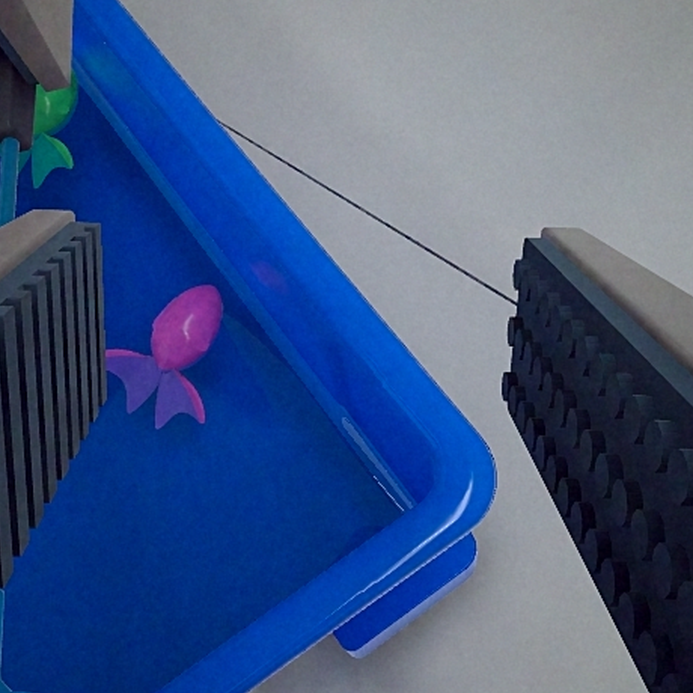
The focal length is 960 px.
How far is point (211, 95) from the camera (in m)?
0.33
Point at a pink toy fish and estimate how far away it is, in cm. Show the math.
Pixel: (199, 323)
Edge pixels: (150, 345), (203, 353)
Size in pixels = √((203 - 150)² + (353 - 345)²) = 54 px
Physical size ≈ 1.4 cm
Distance from the camera = focal length · physical size / size in pixels = 960 · 1.4 / 54 = 24.9 cm
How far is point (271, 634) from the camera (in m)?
0.17
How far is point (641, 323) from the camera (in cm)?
6.9
